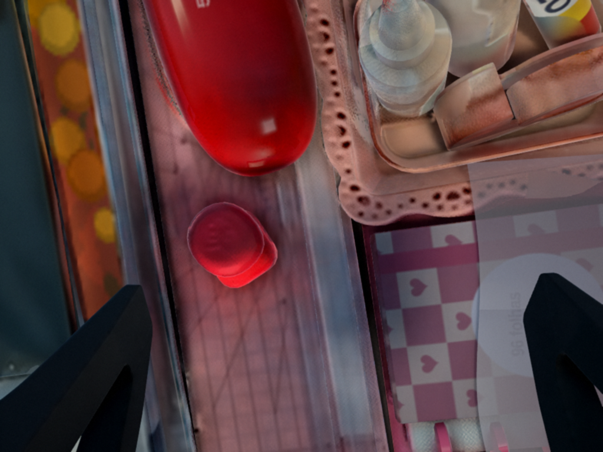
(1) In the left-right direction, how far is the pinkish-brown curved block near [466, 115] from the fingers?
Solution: 6.2 cm right
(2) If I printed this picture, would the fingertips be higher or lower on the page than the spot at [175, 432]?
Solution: Higher
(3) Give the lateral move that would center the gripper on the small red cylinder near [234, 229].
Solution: 3.8 cm left
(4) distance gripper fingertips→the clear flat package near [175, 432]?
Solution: 16.8 cm
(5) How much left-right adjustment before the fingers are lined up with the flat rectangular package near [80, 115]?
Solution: 10.4 cm left
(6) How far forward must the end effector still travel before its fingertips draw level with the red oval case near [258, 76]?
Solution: 15.0 cm
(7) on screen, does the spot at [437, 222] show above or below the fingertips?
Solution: Above
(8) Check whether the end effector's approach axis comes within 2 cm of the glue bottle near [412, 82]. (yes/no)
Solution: No
